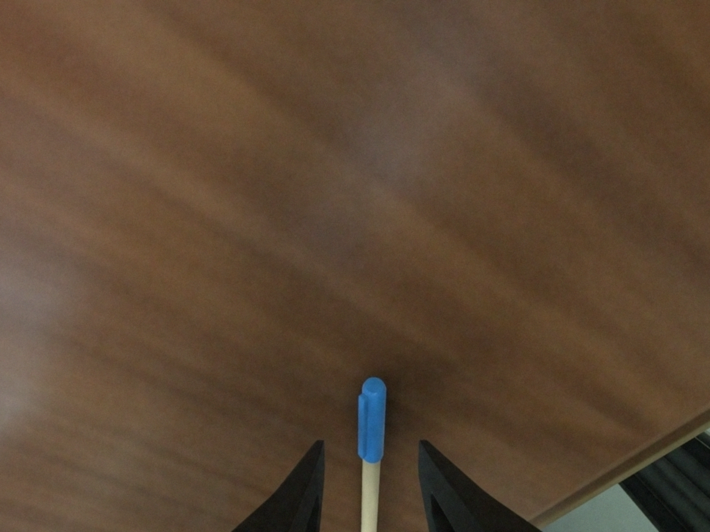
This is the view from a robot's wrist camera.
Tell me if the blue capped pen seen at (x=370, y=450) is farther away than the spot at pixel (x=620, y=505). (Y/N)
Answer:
N
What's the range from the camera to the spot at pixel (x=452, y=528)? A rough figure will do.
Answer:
Somewhere near 7 cm.
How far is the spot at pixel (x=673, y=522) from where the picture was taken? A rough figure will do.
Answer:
Estimated at 23 cm.
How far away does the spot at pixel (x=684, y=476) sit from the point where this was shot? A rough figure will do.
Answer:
Depth: 25 cm.
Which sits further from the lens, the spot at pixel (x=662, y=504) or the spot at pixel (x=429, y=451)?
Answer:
The spot at pixel (x=662, y=504), by depth.
